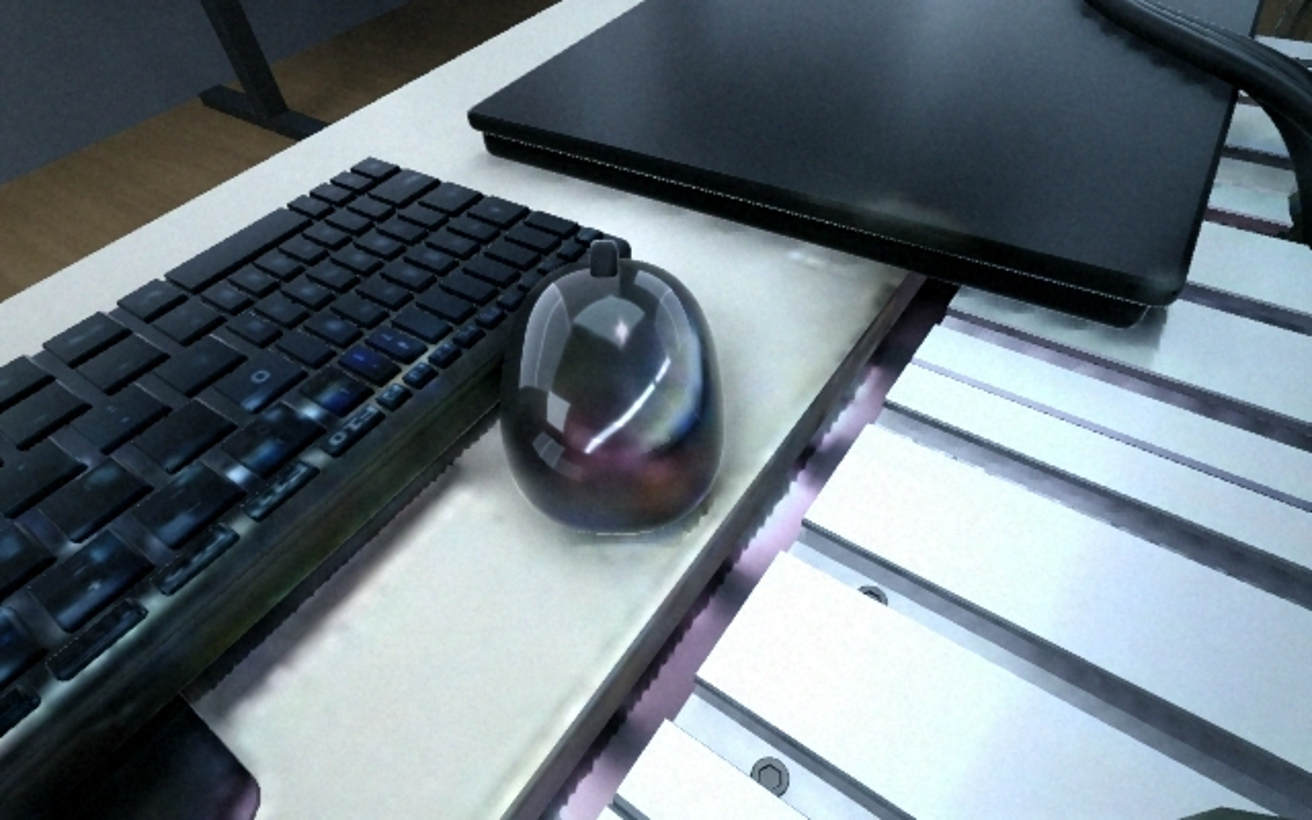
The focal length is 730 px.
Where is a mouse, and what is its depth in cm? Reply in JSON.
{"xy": [648, 392], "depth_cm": 13.8}
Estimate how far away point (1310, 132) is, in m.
0.193
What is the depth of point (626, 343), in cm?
14.6
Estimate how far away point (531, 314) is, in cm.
16.0
